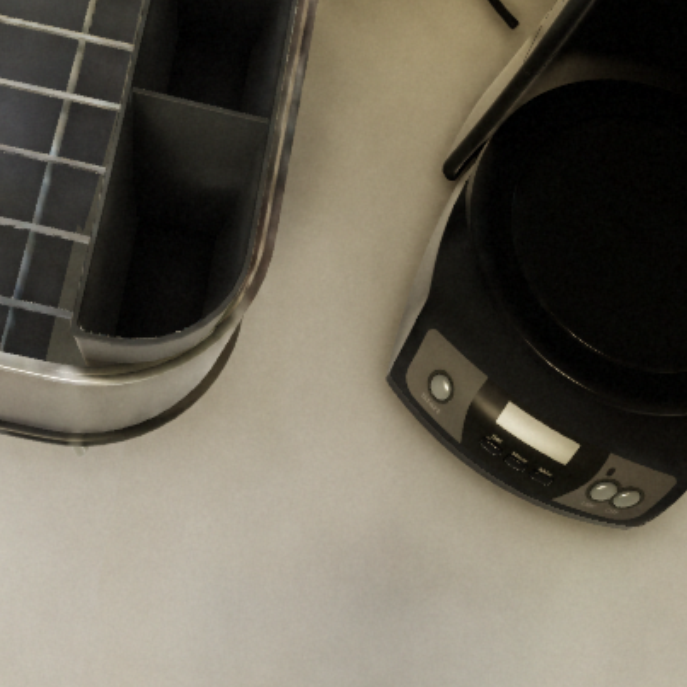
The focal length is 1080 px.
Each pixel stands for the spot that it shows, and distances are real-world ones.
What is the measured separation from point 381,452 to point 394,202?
13.0 centimetres

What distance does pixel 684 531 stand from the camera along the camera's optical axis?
522 mm

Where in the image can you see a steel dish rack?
(65, 418)

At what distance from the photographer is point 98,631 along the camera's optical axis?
0.44 metres

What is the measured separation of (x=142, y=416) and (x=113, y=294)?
0.05m

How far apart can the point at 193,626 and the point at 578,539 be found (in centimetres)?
18.5

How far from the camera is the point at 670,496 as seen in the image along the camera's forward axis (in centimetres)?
48.7

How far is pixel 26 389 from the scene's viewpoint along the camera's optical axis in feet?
1.18

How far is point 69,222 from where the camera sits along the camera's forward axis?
1.547 feet

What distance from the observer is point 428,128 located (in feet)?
1.85

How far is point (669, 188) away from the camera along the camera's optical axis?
20.49 inches

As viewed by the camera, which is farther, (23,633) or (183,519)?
(183,519)

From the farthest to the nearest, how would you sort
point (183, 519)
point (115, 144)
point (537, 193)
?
point (537, 193), point (183, 519), point (115, 144)

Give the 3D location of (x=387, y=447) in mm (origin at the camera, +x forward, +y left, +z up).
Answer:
(500, -21, -48)

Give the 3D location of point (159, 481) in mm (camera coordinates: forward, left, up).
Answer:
(469, 81, -61)

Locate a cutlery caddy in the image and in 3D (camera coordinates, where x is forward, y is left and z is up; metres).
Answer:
(190,164), at (0.396, 0.056, 0.066)

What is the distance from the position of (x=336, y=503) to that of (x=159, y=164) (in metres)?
0.18

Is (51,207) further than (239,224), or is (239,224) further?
(51,207)

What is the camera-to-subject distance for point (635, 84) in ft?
1.76
